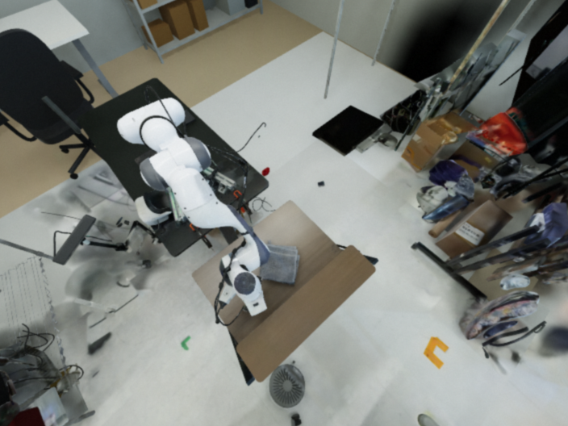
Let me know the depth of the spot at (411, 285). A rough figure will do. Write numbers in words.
One hundred eighty-one centimetres.

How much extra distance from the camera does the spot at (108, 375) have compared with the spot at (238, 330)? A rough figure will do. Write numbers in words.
Fifty-two centimetres.

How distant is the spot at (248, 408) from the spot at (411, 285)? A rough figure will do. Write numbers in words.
One hundred thirty-seven centimetres.

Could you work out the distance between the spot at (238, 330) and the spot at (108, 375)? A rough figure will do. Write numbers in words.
One hundred twenty-one centimetres.

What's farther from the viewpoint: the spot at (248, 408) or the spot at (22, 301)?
The spot at (22, 301).

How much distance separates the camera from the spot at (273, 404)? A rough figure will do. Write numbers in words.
One hundred forty-eight centimetres.

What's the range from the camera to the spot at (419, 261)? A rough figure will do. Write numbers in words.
One hundred eighty-nine centimetres.

